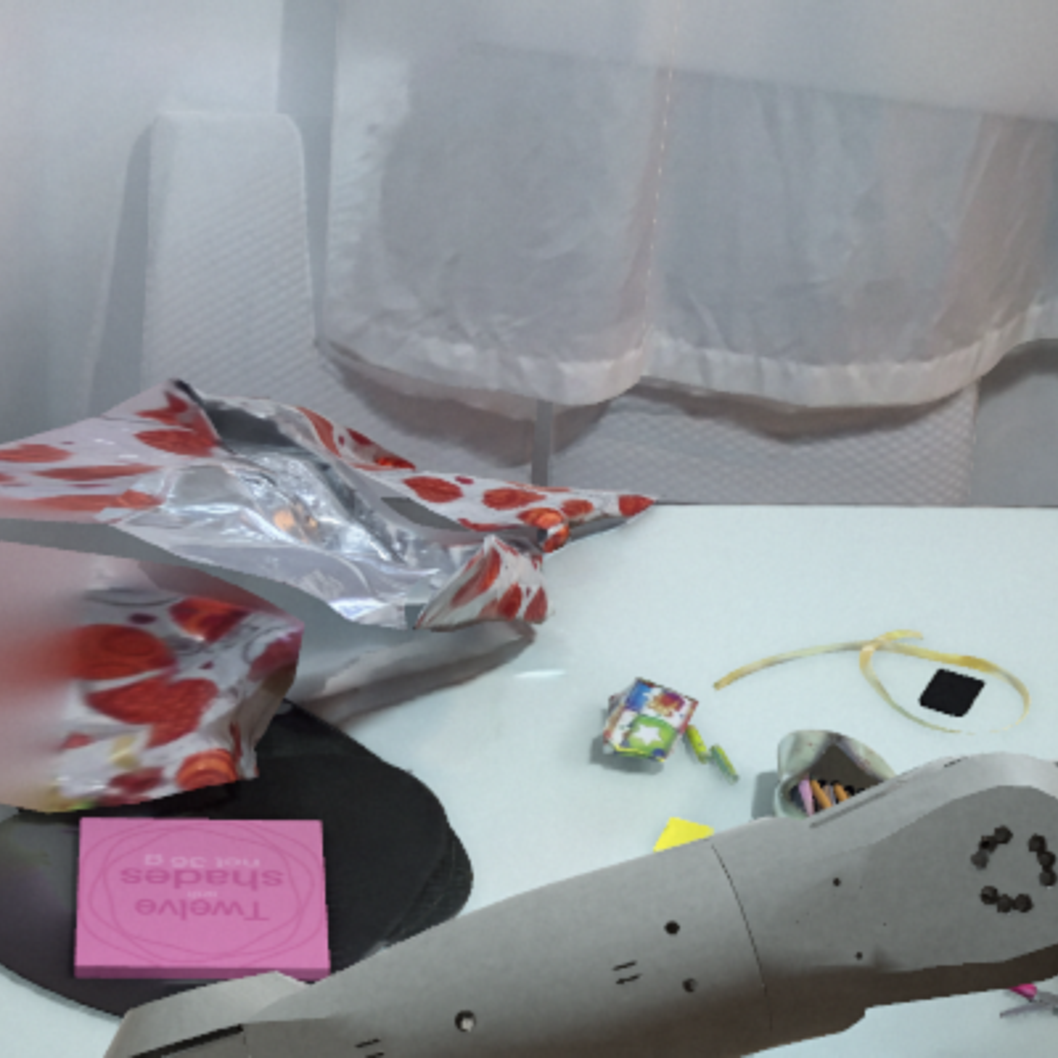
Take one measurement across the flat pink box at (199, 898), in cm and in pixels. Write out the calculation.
Actual size ≈ 19.0 cm
Edges: (76, 897), (325, 900)
Size in the image = sqrt((325 - 76)^2 + (900 - 897)^2) = 249 px
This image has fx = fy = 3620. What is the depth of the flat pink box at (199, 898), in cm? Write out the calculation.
Distance = focal length * actual size / size in the image = 3620 * 19.0 / 249 = 276.2 cm
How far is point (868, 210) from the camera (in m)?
3.49
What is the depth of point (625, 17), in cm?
336.1
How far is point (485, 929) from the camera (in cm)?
185.2
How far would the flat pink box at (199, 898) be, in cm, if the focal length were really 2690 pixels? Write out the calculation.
Distance = focal length * actual size / size in the image = 2690 * 19.0 / 249 = 205.3 cm
